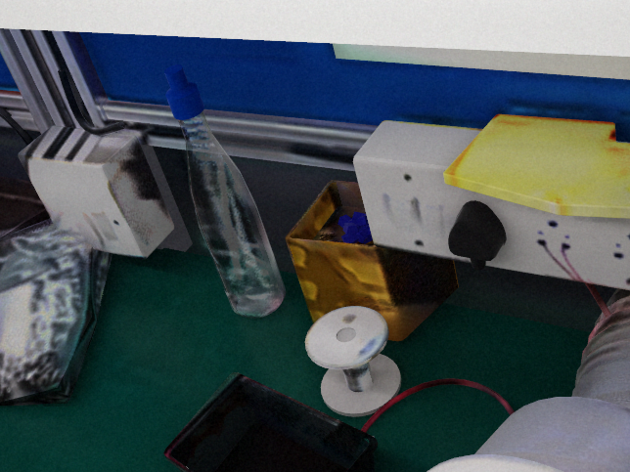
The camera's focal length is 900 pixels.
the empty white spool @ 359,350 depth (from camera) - 70.7 cm
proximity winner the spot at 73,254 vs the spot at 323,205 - the spot at 323,205
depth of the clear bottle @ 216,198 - 77.3 cm
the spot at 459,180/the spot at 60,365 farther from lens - the spot at 60,365
